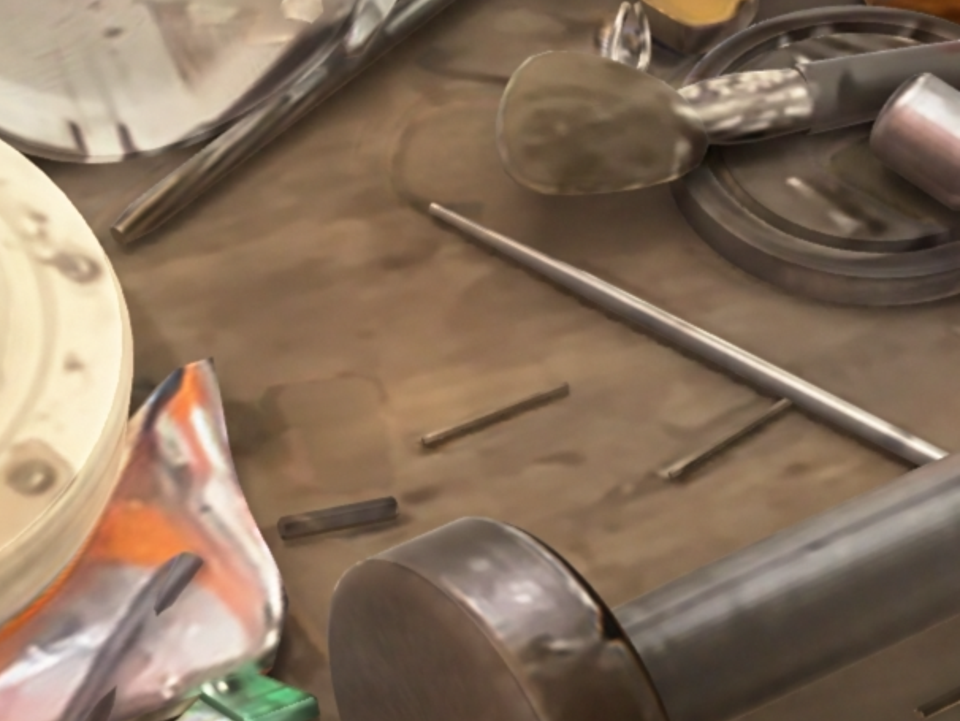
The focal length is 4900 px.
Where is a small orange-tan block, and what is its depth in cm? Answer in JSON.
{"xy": [727, 3], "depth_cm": 114.1}
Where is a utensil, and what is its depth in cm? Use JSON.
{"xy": [548, 105], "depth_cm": 108.8}
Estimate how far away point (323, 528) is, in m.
1.041
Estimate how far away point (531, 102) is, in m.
1.088
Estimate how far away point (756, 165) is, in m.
1.104
